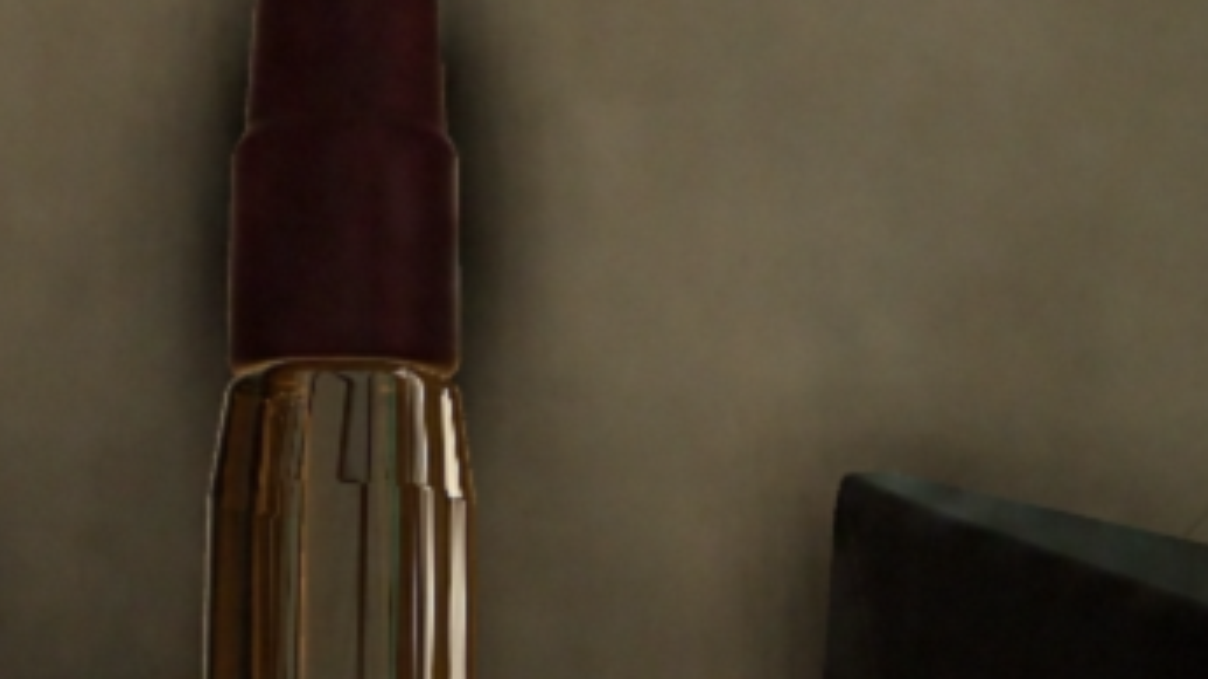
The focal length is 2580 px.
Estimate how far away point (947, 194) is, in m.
0.133
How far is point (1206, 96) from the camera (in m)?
0.135
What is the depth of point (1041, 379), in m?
0.130
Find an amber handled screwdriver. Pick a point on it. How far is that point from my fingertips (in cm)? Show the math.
Where the fingertips would meet: at (366, 607), depth ≈ 11.8 cm
Amber handled screwdriver: at (358, 495), depth ≈ 11.7 cm
Ahead = object depth - fingertip depth = 11.7 - 11.8 = -0.1 cm
Right of the fingertips ≈ 0.0 cm
Down from the fingertips ≈ -0.5 cm
Straight-line distance = √(ahead² + right² + down²) = √((-0.1)² + 0.0² + (-0.5)²) = 0.5 cm
